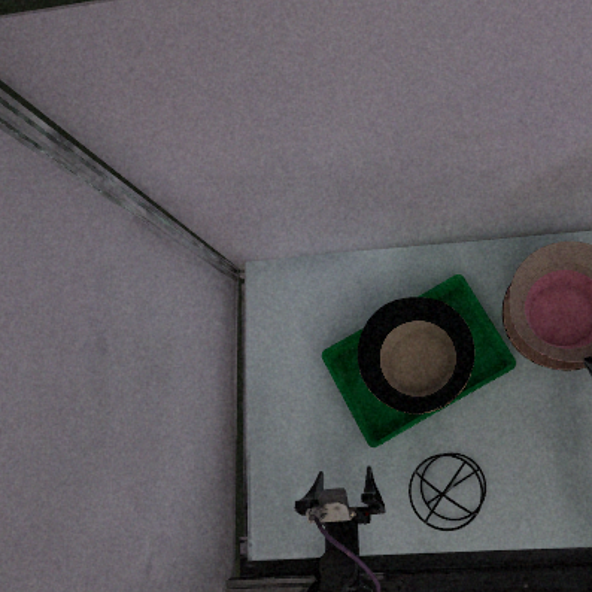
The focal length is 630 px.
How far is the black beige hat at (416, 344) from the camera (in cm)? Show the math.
Actual size: about 24.5 cm
Opposite edges: (416, 297), (416, 413)
Apparent size = 413 - 297 = 116 px
Depth = focal length * actual size / apparent size = 630 * 24.5 / 116 = 133.1 cm
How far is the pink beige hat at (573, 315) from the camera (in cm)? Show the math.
Actual size: about 24.5 cm
Opposite edges: (573, 241), (573, 362)
Apparent size = 362 - 241 = 121 px
Depth = focal length * actual size / apparent size = 630 * 24.5 / 121 = 127.6 cm
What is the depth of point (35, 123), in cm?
82.4
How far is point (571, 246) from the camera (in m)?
1.274
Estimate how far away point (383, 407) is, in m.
1.463
